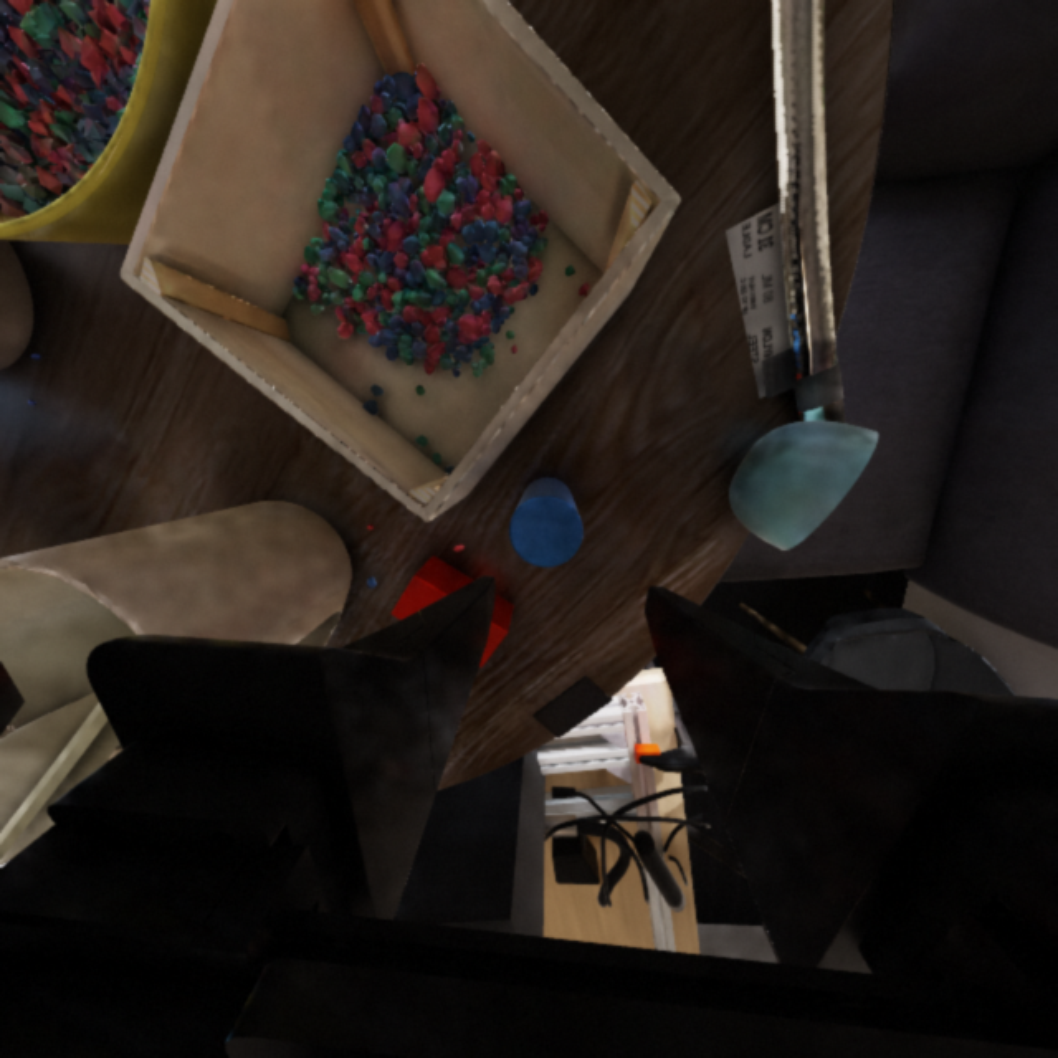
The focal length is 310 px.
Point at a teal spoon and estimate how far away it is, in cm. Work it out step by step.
Location: (776, 470)
Opposite edges: (758, 440), (839, 500)
Span in the image = sqrt((839 - 758)^2 + (500 - 440)^2) = 101 px
Physical span: about 4.0 cm
Depth = focal length * physical span / span in the image = 310 * 4.0 / 101 = 12.3 cm
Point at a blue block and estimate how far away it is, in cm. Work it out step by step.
Location: (539, 511)
Opposite edges: (516, 507), (581, 540)
Span in the image = sqrt((581 - 516)^2 + (540 - 507)^2) = 73 px
Physical span: about 2.9 cm
Depth = focal length * physical span / span in the image = 310 * 2.9 / 73 = 12.3 cm
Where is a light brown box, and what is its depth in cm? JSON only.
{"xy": [338, 222], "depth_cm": 14.6}
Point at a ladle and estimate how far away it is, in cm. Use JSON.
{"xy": [802, 323], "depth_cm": 14.0}
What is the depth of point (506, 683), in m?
0.219
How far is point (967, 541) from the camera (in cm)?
72.9
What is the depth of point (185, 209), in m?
0.106
